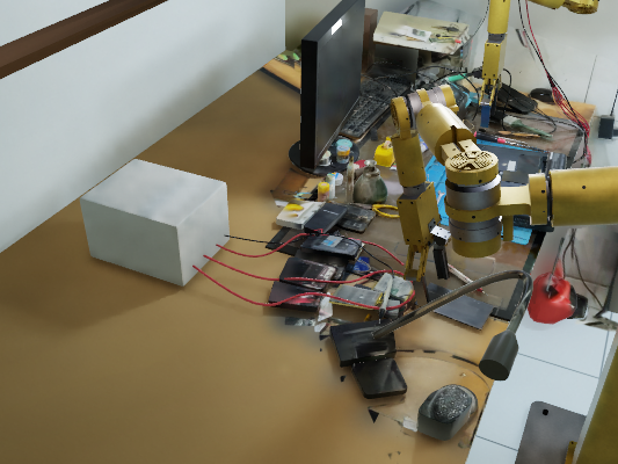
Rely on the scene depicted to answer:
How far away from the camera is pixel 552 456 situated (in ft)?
6.57

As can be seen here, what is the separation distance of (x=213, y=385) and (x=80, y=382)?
233 mm

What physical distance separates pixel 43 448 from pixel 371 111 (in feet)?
4.41

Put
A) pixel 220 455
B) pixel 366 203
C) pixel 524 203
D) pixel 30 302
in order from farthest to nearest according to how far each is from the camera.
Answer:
pixel 366 203, pixel 30 302, pixel 220 455, pixel 524 203

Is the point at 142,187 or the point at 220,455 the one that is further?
the point at 142,187

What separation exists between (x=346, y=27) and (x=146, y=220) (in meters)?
0.71

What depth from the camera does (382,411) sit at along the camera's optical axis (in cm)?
119.3

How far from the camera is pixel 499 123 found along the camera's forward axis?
2.09 metres

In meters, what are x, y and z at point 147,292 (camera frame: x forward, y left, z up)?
(1.438, 0.326, -0.123)

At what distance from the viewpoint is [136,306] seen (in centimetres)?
140.2

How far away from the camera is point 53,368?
1.26 meters

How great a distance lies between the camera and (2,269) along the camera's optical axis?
1.49 meters

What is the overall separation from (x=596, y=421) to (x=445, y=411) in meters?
0.80

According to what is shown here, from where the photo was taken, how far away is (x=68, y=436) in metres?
1.14

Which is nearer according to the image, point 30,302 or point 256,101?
point 30,302

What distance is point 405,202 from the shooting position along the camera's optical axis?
51.16 inches

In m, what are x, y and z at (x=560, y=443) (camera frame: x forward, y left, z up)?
(2.040, -0.715, -0.602)
